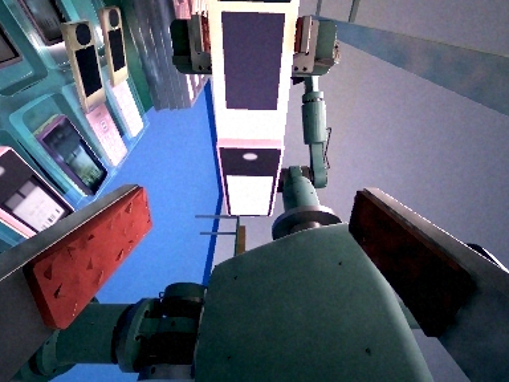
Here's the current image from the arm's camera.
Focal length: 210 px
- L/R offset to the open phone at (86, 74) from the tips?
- Roughly 22.8 centimetres to the left for the open phone at (86, 74).
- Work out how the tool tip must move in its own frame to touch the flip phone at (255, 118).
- I'd say 0.1 centimetres to the right, 2.6 centimetres up and 9.8 centimetres forward.
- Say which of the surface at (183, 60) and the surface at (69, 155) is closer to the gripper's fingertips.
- the surface at (183, 60)
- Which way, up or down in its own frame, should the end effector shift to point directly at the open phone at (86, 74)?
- For pointing at the open phone at (86, 74), the required vertical shift in gripper coordinates is up.
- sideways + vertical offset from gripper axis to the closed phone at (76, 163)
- The alignment correction needed for the closed phone at (76, 163) in the end effector's frame is 24.7 centimetres to the left and 3.9 centimetres down.
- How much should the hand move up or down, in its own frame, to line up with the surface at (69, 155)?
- The TCP, moving up or down in gripper coordinates to center on the surface at (69, 155), needs to go 2.7 centimetres down.
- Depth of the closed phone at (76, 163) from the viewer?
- The camera is 28.8 centimetres from the closed phone at (76, 163).
